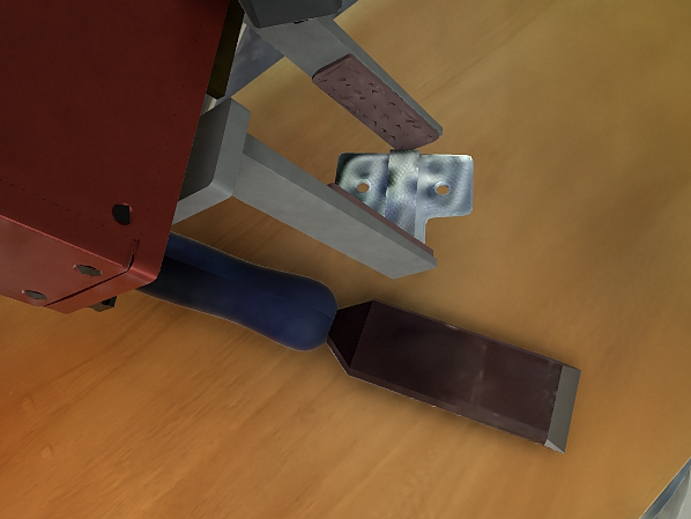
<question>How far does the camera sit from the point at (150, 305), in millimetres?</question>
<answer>304</answer>
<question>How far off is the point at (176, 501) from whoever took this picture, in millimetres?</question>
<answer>262</answer>
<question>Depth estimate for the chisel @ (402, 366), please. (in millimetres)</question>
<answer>265</answer>
